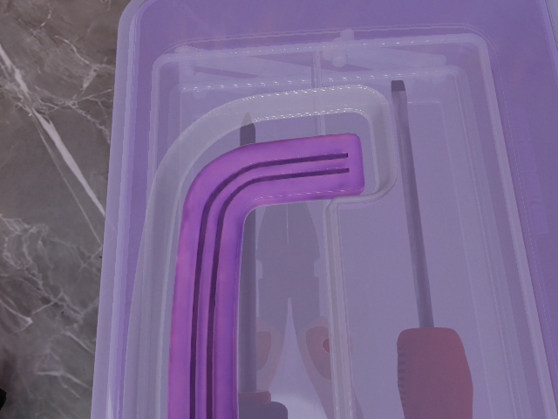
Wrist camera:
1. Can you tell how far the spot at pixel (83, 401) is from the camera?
The depth is 22.6cm.
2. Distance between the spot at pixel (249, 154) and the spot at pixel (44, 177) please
About 19.3cm apart.
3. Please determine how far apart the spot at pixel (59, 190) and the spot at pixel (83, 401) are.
My estimate is 12.1cm.
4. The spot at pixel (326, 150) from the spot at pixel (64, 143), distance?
They're about 20.9cm apart.
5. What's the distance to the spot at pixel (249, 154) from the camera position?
12.2cm from the camera.
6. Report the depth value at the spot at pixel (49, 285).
Roughly 24.3cm.
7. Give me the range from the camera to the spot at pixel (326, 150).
It's about 12.1cm away.
